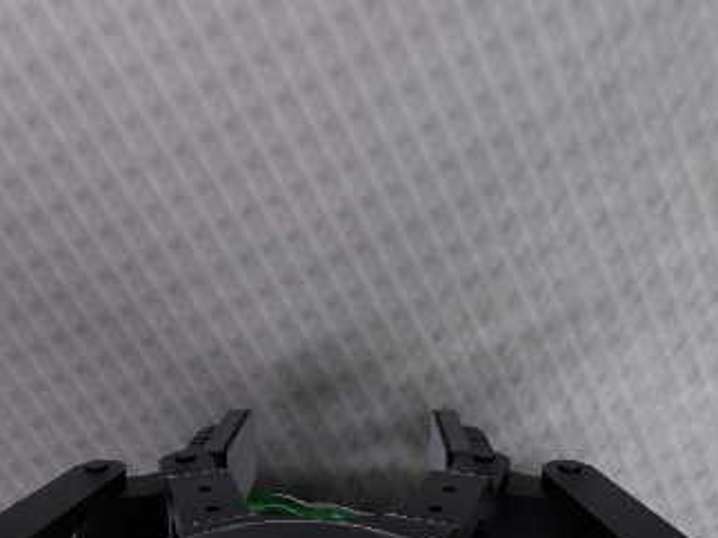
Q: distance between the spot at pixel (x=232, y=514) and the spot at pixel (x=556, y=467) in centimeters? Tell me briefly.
About 7.4 centimetres.
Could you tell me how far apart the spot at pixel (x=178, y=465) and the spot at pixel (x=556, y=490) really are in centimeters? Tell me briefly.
About 8.3 centimetres, straight-line.
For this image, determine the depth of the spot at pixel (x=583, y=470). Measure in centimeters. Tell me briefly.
Roughly 15.3 centimetres.
